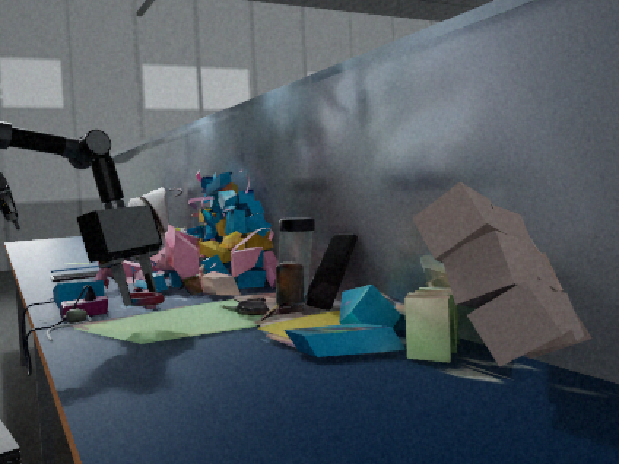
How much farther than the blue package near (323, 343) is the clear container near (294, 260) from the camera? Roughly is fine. It's 0.30 m farther away.
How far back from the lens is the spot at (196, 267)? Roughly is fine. Estimated at 1.39 m.
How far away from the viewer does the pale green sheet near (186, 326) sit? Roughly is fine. 1.03 m.
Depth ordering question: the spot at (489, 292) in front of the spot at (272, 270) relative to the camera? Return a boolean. True
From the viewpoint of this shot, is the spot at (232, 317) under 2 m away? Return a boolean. True
